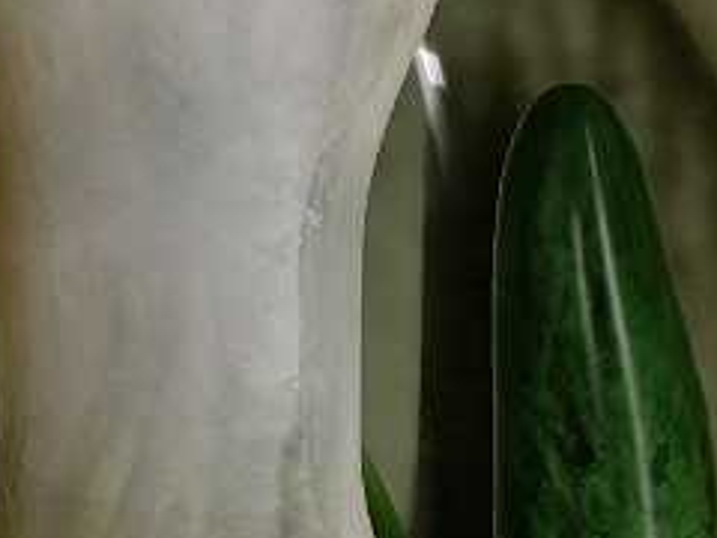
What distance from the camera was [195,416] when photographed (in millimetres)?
123

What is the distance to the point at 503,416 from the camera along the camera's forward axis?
15.0cm

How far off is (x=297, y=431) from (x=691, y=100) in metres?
0.069

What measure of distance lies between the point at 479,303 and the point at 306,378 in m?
0.041

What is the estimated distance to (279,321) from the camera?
0.402 feet

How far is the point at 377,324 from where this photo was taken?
0.524 ft

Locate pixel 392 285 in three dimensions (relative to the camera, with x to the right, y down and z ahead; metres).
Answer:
(0.004, 0.002, 0.158)

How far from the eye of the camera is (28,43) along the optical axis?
0.363ft

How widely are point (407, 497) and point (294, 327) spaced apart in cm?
5.3

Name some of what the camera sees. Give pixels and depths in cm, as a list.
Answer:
- green cucumber [578,416]: 14.2 cm

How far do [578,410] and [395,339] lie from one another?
2.7 cm

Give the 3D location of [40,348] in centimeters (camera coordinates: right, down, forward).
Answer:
(-3.1, 0.8, 12.6)

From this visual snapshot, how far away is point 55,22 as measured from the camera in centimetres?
10.8

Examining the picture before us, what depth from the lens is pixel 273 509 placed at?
12.9 cm

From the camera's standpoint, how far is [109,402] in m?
0.124
